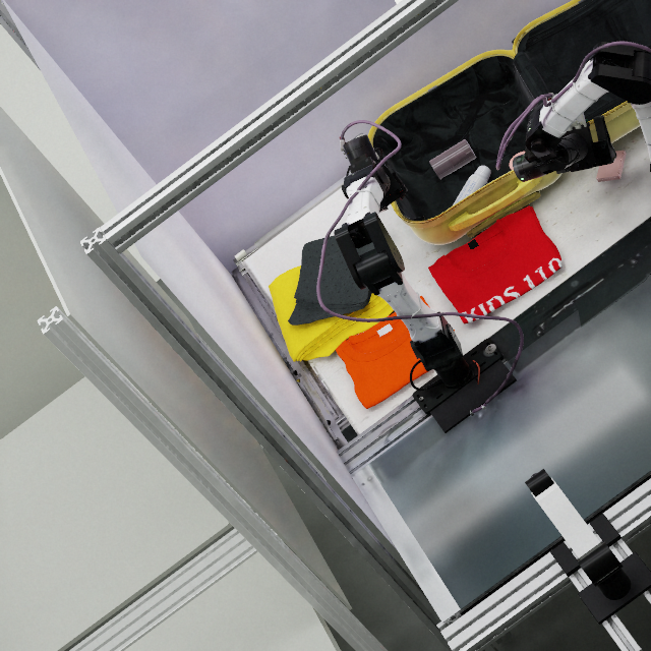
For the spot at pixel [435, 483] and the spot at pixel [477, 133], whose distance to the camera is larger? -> The spot at pixel [477, 133]
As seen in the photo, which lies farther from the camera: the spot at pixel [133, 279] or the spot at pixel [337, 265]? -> The spot at pixel [337, 265]
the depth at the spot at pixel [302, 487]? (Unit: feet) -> 10.8 feet
